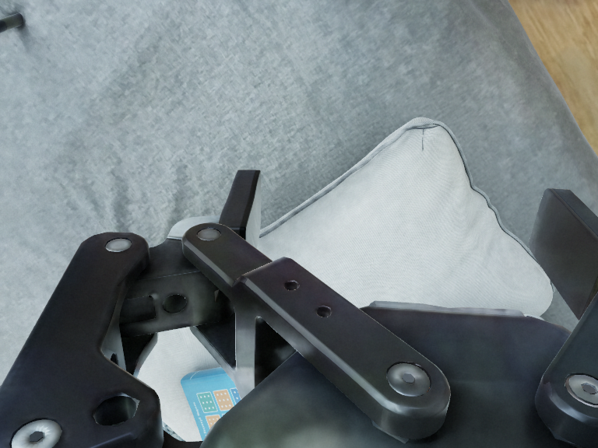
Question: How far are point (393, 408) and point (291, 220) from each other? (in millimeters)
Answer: 672 millimeters.

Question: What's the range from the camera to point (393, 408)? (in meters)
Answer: 0.067 meters.

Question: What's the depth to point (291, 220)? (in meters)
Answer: 0.737 meters.

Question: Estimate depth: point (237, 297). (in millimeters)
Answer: 95 millimeters.

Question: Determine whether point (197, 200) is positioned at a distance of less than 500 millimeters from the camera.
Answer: No.

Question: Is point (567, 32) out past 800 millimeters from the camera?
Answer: Yes.

